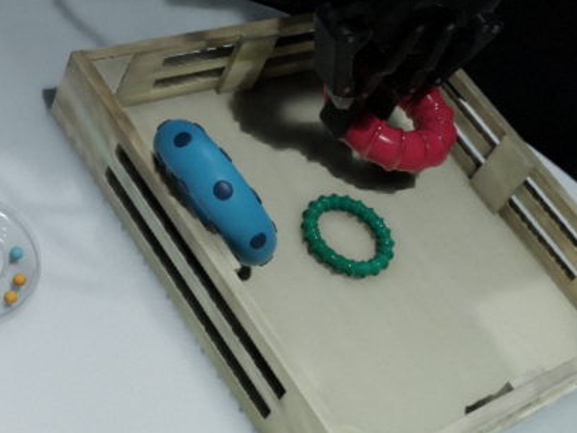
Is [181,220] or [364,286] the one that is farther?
[364,286]

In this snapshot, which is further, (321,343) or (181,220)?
(321,343)

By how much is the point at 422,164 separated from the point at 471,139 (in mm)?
89

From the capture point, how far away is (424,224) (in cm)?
76.0

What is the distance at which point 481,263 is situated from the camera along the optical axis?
0.757 meters

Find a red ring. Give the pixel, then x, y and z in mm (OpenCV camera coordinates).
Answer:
(423, 104), at (91, -75, 757)

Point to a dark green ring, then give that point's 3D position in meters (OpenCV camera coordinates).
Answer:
[340,261], at (0.032, 0.027, 0.690)

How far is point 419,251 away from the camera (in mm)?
741

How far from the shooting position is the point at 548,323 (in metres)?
0.746

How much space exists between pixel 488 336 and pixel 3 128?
32.6cm

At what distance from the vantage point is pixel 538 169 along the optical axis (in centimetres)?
76.2

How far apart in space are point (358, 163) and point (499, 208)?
0.349ft

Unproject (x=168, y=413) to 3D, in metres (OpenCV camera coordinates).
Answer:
(-0.062, 0.103, 0.589)

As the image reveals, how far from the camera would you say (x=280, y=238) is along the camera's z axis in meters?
0.698

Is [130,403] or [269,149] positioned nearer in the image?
[130,403]

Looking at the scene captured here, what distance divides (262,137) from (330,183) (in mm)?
54

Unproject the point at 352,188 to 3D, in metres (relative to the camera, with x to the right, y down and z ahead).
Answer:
(0.043, -0.018, 0.754)

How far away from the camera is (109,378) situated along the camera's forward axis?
1.930ft

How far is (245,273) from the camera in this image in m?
0.668
